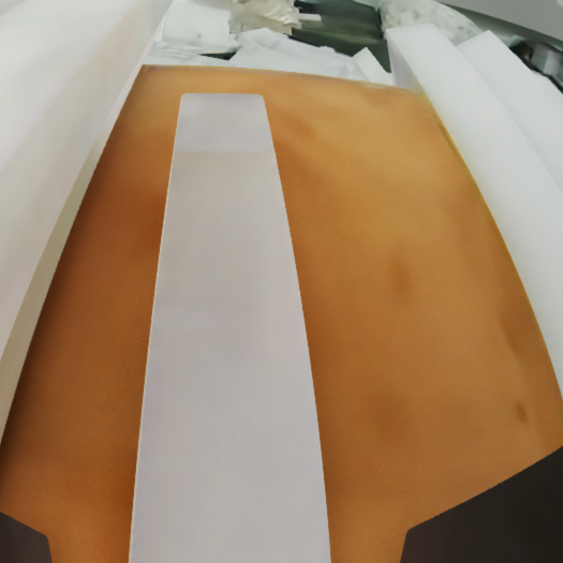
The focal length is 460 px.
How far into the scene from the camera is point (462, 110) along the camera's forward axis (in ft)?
0.93

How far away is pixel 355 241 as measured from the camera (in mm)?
174

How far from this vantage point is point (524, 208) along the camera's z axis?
0.22m

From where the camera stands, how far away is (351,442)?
4.63 inches

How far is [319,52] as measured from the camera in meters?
1.69

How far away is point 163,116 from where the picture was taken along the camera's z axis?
229mm

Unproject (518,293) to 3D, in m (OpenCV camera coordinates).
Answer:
(0.095, 0.004, 0.167)

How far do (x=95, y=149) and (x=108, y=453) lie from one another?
13.6cm

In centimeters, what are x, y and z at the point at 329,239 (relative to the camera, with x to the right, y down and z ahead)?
(1.8, -1.6, 17.3)

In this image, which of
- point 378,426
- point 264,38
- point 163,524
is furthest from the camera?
point 264,38

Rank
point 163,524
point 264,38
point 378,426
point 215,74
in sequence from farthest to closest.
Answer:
point 264,38, point 215,74, point 378,426, point 163,524

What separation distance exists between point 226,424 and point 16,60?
0.15 metres

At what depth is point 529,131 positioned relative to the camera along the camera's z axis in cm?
29.1

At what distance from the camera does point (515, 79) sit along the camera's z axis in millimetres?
325

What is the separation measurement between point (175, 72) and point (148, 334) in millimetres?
210

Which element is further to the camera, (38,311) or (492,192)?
(492,192)

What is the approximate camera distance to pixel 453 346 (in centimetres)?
14.5

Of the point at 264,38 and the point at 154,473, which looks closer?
the point at 154,473

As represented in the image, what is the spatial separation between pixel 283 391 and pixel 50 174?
91 millimetres

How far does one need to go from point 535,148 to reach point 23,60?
1.009ft

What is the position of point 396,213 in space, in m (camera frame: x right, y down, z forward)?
(0.049, -0.028, 0.190)

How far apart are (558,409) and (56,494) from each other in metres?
0.15
